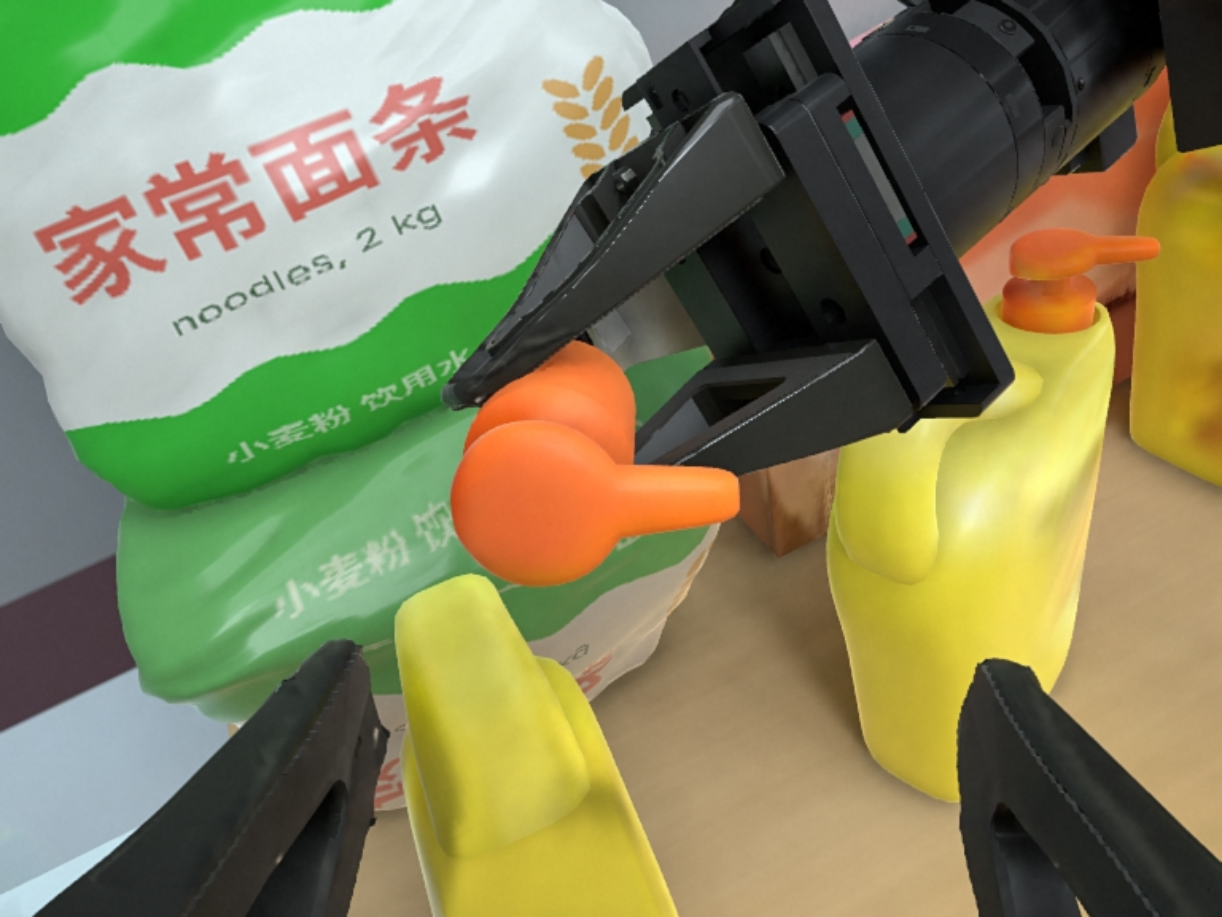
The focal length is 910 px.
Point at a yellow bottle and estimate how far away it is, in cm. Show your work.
Position in the image: (552, 782)
Endpoints: (407, 810), (601, 732)
Apparent size = sqrt((601 - 407)^2 + (810 - 732)^2) = 209 px
Real size: about 5.8 cm
Distance = focal length * real size / apparent size = 910 * 5.8 / 209 = 25.3 cm
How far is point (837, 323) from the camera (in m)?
0.19
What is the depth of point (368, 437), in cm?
36.0
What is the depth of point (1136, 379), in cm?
53.6
